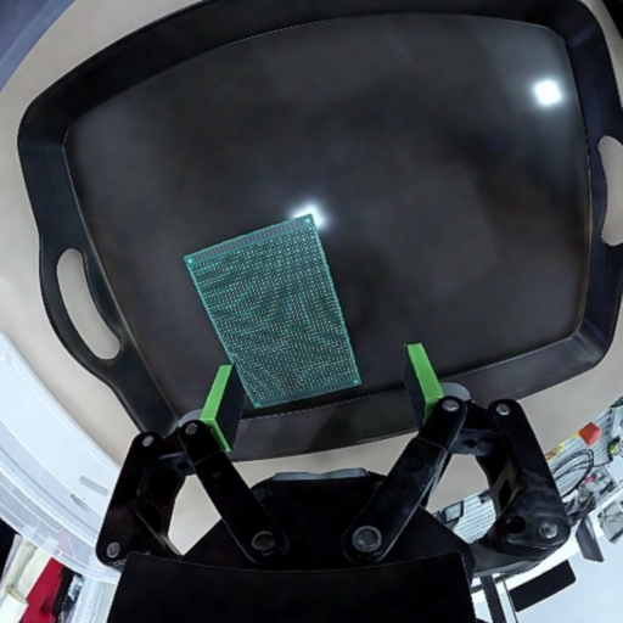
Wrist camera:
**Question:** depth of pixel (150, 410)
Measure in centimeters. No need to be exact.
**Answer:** About 21 centimeters

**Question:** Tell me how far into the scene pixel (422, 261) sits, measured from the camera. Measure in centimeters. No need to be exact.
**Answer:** About 18 centimeters

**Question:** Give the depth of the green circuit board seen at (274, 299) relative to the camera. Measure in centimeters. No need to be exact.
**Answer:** About 19 centimeters

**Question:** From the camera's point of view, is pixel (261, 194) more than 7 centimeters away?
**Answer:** Yes

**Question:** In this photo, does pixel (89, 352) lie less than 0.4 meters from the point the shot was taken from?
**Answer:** Yes

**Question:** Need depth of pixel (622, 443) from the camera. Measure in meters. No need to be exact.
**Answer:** About 0.51 meters

